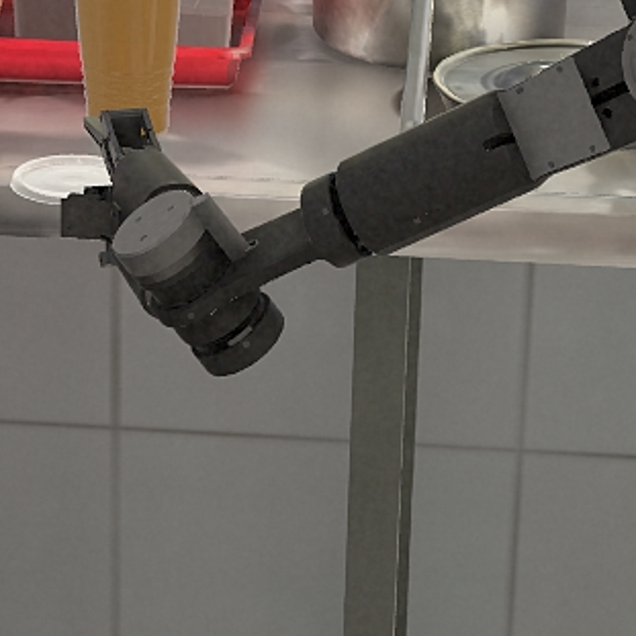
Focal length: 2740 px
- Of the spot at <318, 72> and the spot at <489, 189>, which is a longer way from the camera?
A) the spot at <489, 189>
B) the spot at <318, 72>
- B
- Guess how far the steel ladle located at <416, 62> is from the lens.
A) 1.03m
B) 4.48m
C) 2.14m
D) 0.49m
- C
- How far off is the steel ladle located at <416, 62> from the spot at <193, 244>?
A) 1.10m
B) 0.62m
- B
